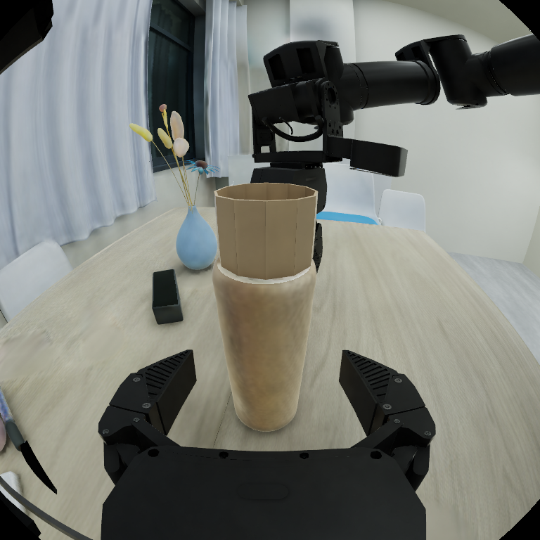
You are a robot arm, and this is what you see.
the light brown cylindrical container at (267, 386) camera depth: 0.159 meters
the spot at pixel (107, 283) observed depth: 0.432 meters
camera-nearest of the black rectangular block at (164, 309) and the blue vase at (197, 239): the black rectangular block
